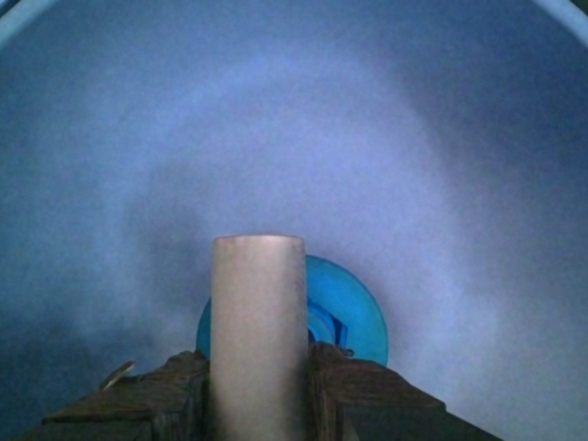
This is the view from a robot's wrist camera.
### How much distance separates the camera from pixel (153, 392)?
A: 7.9 inches B: 16.2 inches C: 3.8 inches D: 1.9 inches
C

### Need depth of pixel (177, 126) from the camera.
A: 6.0 inches B: 11.6 inches
A

### Camera-to-pixel (481, 362) range?
A: 6.1 inches B: 11.7 inches
A

### Estimate the camera's range to pixel (481, 324).
A: 10.6 inches B: 6.2 inches
B

### Find the real distance, not the image one, between pixel (481, 362) and pixel (481, 324).
0.3 inches

